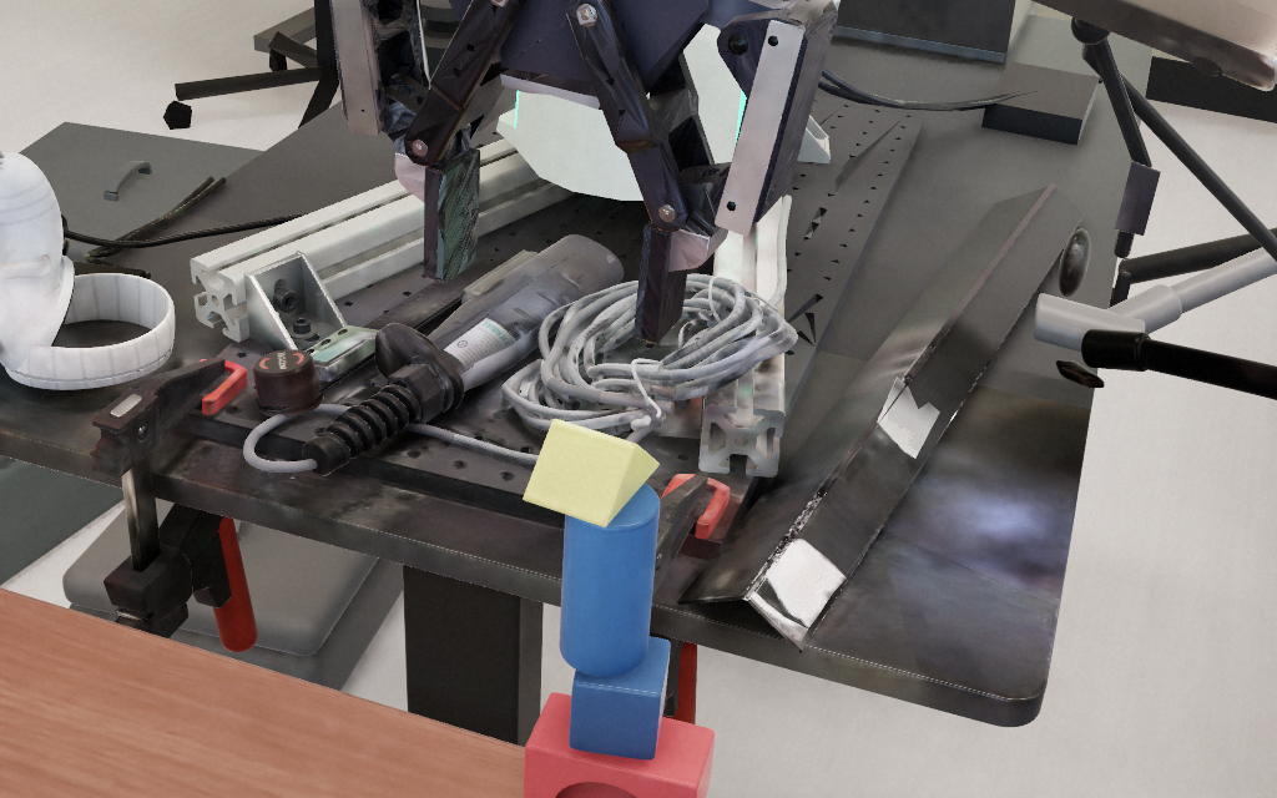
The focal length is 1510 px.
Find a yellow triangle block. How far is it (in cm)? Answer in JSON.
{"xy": [600, 470], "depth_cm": 46.7}
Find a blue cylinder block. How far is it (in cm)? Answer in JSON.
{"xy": [614, 566], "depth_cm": 47.0}
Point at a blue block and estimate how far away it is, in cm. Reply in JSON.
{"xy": [605, 727], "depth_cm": 49.9}
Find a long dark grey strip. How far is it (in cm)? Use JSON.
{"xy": [902, 420], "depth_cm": 80.2}
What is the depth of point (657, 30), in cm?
39.0
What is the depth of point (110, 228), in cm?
208.2
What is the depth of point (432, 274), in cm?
45.6
